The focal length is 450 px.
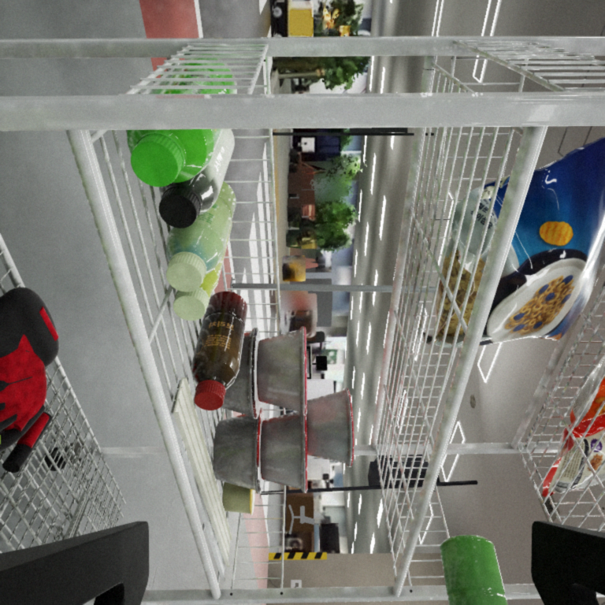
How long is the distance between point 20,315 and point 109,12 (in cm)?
98.1

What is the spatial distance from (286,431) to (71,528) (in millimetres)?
404

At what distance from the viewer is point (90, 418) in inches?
40.93

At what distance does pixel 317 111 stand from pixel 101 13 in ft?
3.85

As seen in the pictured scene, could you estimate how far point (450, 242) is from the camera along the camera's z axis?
466 mm

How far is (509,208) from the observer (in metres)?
0.29

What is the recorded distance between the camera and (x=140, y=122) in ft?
0.82

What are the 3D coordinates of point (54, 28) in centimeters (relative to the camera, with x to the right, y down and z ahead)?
(-49.9, -55.1, 90.2)

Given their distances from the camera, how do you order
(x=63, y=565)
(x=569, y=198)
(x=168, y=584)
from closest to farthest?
1. (x=63, y=565)
2. (x=569, y=198)
3. (x=168, y=584)

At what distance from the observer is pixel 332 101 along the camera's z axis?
0.809ft

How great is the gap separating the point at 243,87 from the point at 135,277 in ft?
3.74

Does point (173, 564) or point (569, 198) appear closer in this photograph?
point (569, 198)

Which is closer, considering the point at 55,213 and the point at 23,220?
the point at 23,220

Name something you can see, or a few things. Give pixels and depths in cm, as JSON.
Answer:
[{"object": "noodle bowl", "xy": [288, 445], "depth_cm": 62.0}, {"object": "noodle cup", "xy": [283, 355], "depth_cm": 58.5}, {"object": "green bottle", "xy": [482, 577], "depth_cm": 45.2}, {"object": "white rack", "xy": [435, 108], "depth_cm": 24.8}, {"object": "off-white strip", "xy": [216, 515], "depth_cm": 60.8}]

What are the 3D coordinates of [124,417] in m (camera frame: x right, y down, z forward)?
(-0.491, 0.318, 1.234)

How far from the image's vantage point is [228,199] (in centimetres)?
47.7

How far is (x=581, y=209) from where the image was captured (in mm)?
428

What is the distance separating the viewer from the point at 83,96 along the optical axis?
0.25 metres
